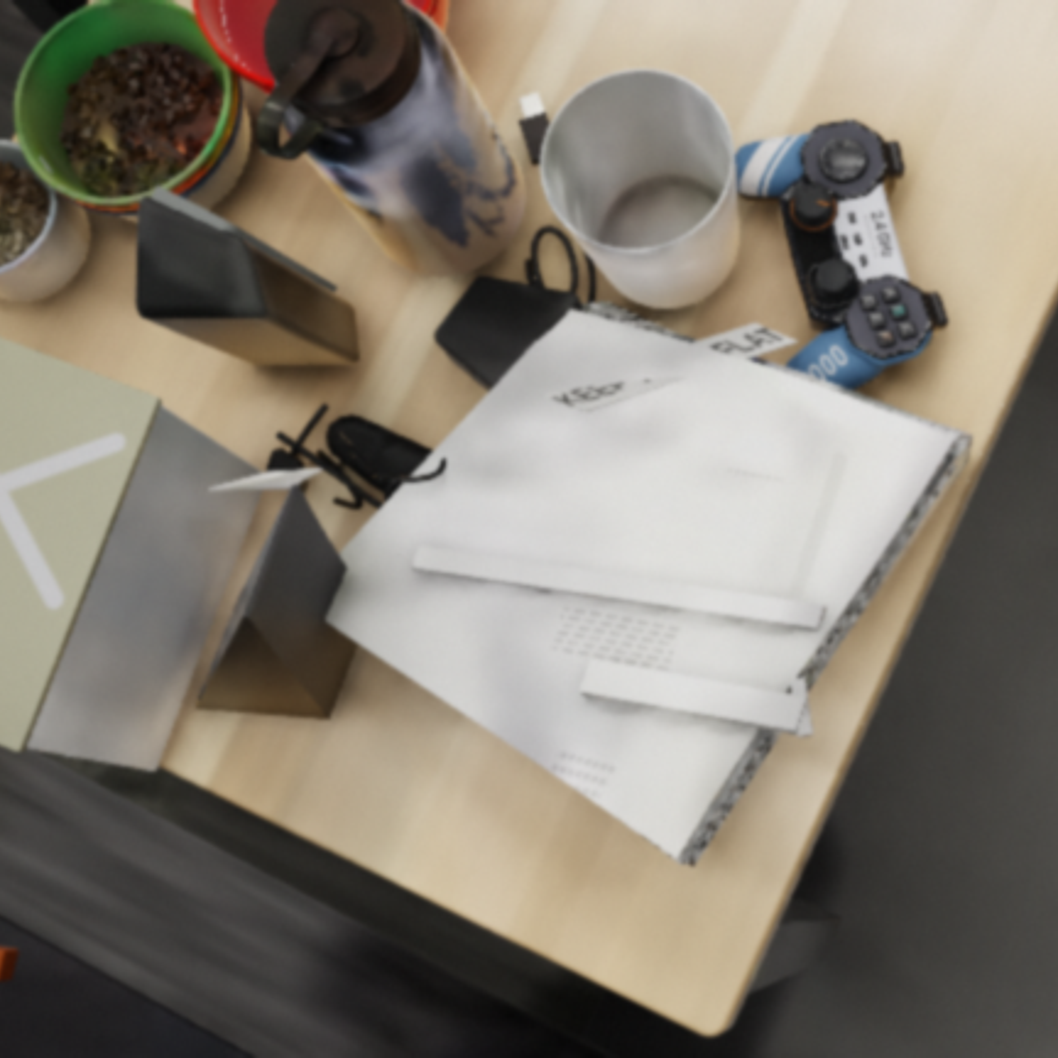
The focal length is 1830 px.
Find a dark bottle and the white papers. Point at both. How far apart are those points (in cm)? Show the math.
Dark bottle: pixel (466, 214), depth ≈ 96.4 cm
White papers: pixel (591, 633), depth ≈ 90.5 cm
Difference across the image ≈ 22.9 cm
Depth difference = 96.4 − 90.5 = 5.9 cm
Straight-line distance = √(difference across the image² + depth difference²) = √(22.9² + 5.9²) = 23.6 cm
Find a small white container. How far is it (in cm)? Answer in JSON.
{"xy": [33, 270], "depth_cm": 101.6}
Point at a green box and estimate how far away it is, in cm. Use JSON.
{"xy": [11, 606], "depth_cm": 85.8}
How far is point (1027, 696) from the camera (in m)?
1.990
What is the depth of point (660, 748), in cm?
87.9
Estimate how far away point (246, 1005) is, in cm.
202.2
